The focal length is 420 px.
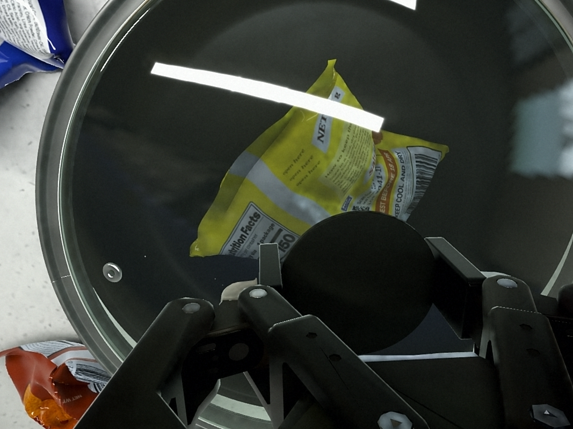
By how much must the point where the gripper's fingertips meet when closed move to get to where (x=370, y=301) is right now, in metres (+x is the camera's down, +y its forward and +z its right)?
(0.014, -0.017, 0.006)

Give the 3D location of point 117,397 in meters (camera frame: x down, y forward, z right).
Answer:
(0.036, 0.080, -0.033)

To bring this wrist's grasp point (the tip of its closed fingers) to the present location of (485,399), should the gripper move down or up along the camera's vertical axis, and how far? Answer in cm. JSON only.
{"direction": "down", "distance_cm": 1.8}

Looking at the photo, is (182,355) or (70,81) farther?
(70,81)

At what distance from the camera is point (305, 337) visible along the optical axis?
9.2 cm

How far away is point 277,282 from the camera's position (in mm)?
130

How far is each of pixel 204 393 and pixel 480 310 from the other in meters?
0.083

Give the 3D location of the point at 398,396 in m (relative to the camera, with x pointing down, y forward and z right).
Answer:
(0.032, 0.076, 0.020)

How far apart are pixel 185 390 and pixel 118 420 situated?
4.0cm

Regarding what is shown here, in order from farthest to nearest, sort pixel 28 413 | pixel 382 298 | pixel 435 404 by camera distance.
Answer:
1. pixel 28 413
2. pixel 382 298
3. pixel 435 404

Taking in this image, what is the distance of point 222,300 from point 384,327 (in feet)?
0.219

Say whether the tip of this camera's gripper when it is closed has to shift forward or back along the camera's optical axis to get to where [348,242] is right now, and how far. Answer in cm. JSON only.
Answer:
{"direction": "back", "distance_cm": 2.4}

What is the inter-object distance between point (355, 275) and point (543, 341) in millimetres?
68

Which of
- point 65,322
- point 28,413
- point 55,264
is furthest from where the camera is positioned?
point 65,322

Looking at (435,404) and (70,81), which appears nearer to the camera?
(435,404)

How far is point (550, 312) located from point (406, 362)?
0.051 metres

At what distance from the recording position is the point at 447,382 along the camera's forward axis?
8.8cm

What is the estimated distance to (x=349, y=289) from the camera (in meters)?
0.152

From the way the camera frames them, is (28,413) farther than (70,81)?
Yes

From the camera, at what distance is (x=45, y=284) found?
29.8 cm

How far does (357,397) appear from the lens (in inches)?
2.93

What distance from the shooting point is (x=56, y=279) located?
0.199 metres

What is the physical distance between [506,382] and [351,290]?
0.248ft

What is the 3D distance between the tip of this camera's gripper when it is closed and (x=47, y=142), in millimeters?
138

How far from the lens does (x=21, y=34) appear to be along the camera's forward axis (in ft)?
0.652

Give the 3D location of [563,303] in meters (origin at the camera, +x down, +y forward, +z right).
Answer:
(0.024, 0.117, 0.075)

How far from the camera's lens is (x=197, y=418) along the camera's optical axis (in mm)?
108
